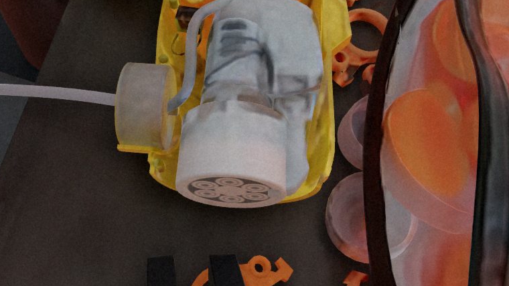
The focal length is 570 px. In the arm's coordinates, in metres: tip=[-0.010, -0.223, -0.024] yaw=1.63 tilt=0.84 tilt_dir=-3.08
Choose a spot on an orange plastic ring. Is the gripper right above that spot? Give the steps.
Orange plastic ring: pixel (266, 280)
Going straight down, the gripper lands at: (186, 275)
Gap right in the image ≈ 0.026 m
Gap up in the image ≈ -0.004 m
Image right, in the arm's axes = (cos(yaw), sin(yaw)) = (cos(1.63), sin(1.63)) = (-0.059, 0.998)
Image up, in the arm's axes = (-sin(yaw), cos(yaw)) = (-0.998, -0.059)
Move = gap right × image right + gap up × image up = 0.026 × (-0.059, 0.998) + (-0.004) × (-0.998, -0.059) = (0.002, 0.026) m
Goal = tip + move = (-0.010, -0.223) + (0.002, 0.026) = (-0.008, -0.197) m
Distance to move = √(0.002² + 0.026²) = 0.026 m
Lined up (within 0.02 m)? 0.026 ≥ 0.02, so no
